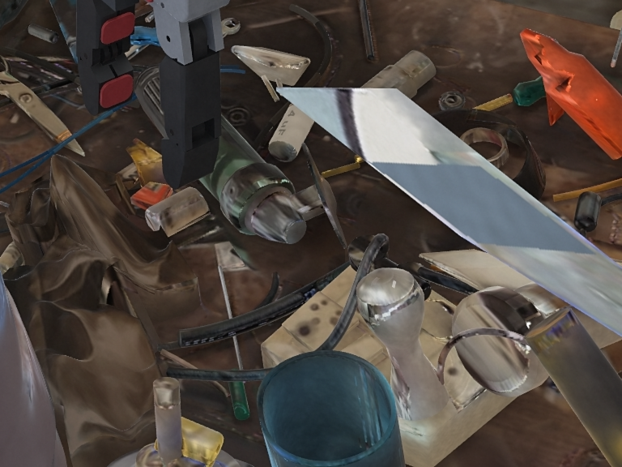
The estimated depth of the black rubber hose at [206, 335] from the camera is 1.68 m.
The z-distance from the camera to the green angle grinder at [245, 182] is 1.74 m.
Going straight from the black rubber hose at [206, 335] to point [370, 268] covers 0.18 m.
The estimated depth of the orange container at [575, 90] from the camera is 1.78 m.
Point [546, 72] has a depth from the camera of 1.79 m.
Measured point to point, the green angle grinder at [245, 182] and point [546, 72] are 0.30 m apart.
